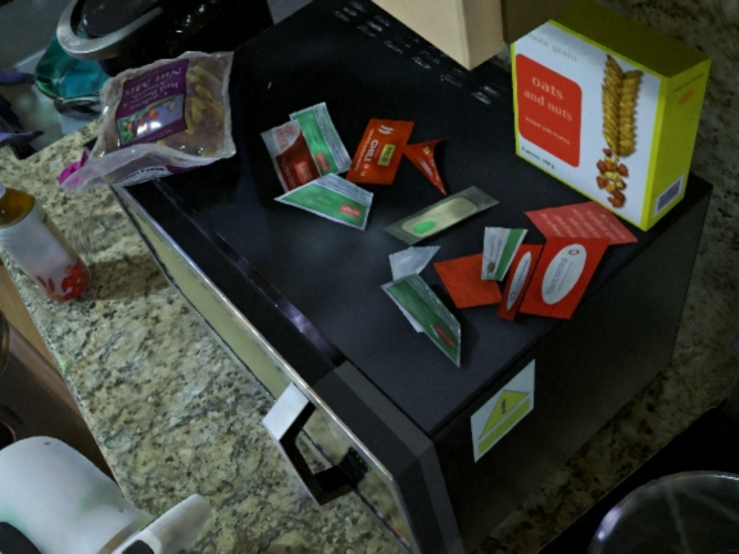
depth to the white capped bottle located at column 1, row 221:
0.941 m.
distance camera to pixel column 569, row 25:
0.524 m.
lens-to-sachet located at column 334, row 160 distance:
0.704 m.
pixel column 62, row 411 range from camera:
1.473 m.
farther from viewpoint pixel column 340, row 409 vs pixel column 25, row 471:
Pixel column 25, row 471.
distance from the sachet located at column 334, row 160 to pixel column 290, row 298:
0.146 m.
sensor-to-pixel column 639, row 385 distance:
0.799 m.
